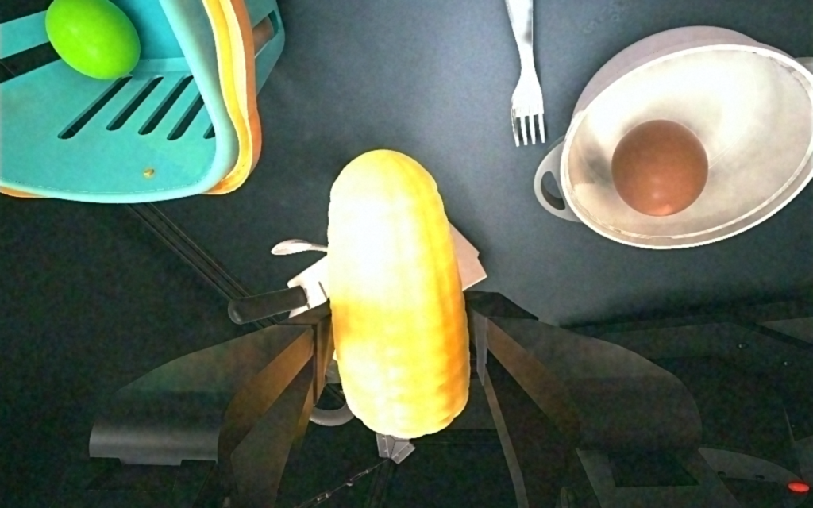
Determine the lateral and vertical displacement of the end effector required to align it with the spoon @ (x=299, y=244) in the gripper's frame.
Move 7.9 cm to the left and 4.9 cm down.

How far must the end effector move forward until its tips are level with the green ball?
Something like 19.0 cm.

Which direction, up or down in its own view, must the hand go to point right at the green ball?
The gripper should go up.

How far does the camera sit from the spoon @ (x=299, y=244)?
Close to 32.3 cm.

